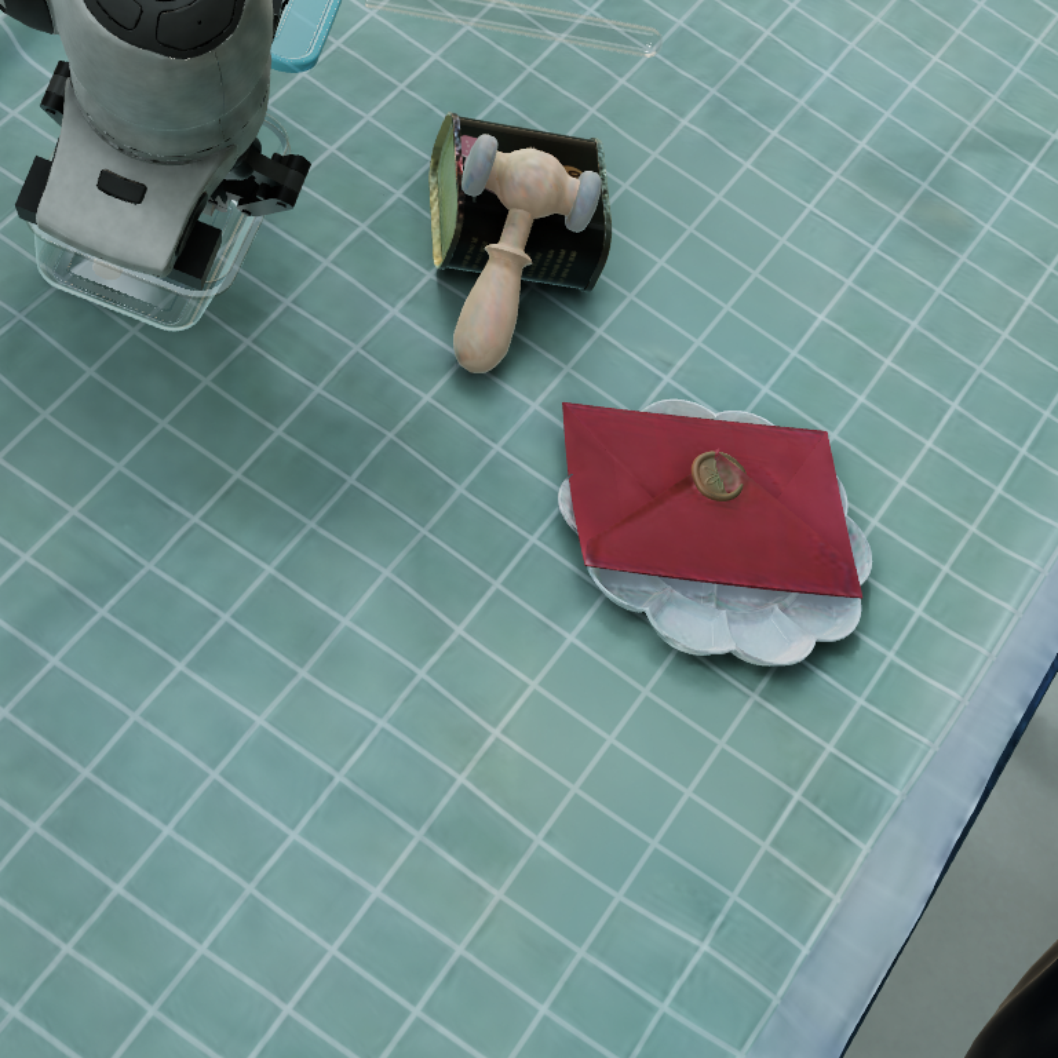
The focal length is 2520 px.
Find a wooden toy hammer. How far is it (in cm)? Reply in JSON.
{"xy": [536, 194], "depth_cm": 140.0}
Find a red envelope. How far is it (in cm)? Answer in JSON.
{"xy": [657, 496], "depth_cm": 137.8}
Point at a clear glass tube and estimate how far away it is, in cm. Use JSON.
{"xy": [566, 21], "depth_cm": 158.7}
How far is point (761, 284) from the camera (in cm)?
153.1
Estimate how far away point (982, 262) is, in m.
1.602
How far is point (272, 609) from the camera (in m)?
1.282
